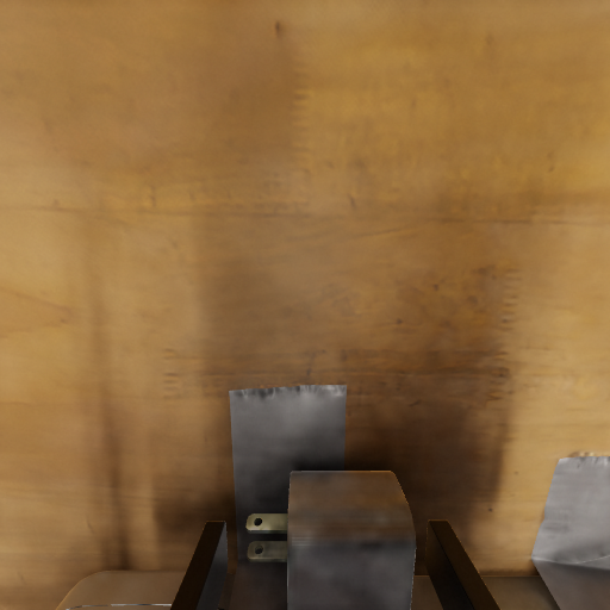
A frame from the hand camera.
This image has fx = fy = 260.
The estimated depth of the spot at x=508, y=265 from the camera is 3.8 inches.
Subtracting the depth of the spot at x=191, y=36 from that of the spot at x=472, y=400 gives 0.8 inches.
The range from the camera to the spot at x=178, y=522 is 4.4 inches.
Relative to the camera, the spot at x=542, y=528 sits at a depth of 4.5 inches.
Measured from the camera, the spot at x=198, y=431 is 4.2 inches away.
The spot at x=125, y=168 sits 3.5 inches from the camera.
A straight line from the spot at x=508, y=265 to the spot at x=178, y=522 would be 6.8 inches long.
